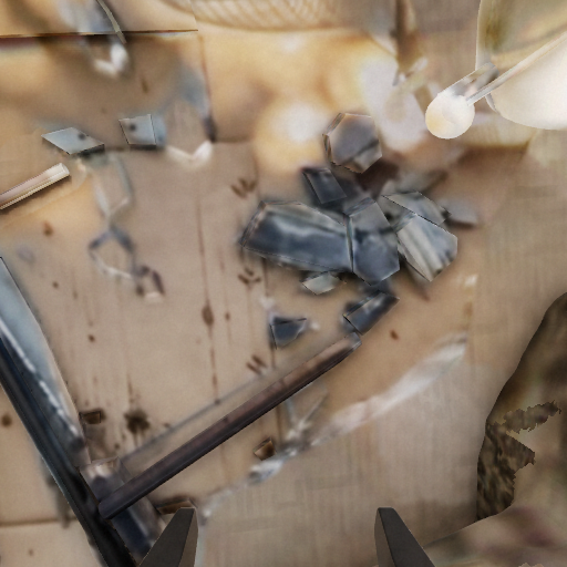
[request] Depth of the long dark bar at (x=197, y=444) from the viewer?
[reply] About 31.2 centimetres from the camera.
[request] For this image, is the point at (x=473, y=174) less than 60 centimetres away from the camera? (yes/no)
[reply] Yes
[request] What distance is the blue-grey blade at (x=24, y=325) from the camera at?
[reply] The depth is 32.1 centimetres.
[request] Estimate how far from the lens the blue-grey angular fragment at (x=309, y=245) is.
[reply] Roughly 31.9 centimetres.
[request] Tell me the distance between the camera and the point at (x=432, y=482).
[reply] Approximately 34.8 centimetres.
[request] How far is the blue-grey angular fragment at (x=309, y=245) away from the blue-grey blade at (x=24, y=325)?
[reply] Just about 22.7 centimetres.
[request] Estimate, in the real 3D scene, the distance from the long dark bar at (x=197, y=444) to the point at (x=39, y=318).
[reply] My estimate is 15.9 centimetres.
